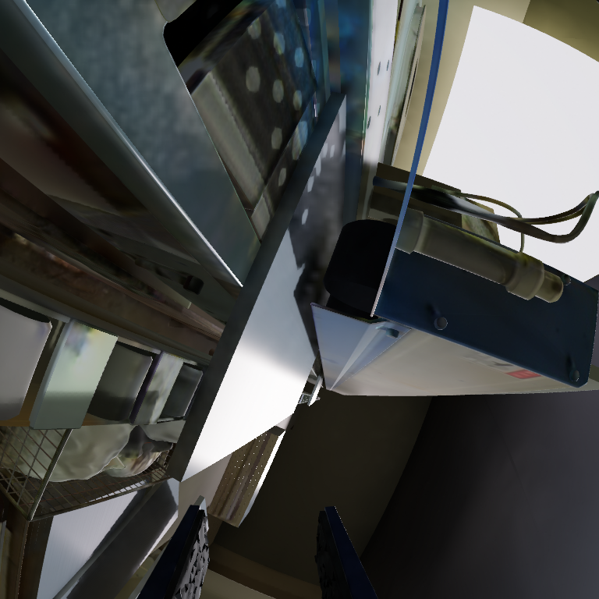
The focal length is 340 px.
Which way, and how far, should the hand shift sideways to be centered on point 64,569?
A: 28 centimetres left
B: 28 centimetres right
A

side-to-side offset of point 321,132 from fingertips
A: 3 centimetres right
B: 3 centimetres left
A

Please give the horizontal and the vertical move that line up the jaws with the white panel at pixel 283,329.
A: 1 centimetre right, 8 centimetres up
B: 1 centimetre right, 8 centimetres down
A

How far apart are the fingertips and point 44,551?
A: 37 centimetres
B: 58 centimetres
A

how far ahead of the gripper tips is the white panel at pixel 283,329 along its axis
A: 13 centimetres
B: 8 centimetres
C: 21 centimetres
A

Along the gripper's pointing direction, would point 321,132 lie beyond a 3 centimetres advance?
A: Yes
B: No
A

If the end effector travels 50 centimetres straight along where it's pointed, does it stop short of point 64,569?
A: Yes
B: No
B

